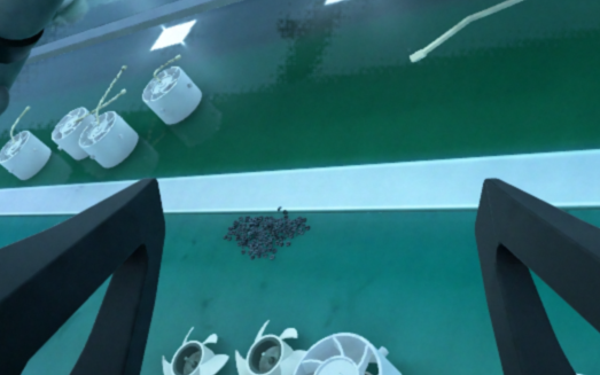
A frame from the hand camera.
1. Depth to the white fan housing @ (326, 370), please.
That's 294 mm.
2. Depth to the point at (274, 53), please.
That's 600 mm.
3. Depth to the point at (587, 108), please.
That's 357 mm.
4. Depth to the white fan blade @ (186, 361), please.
That's 384 mm.
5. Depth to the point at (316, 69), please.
That's 541 mm.
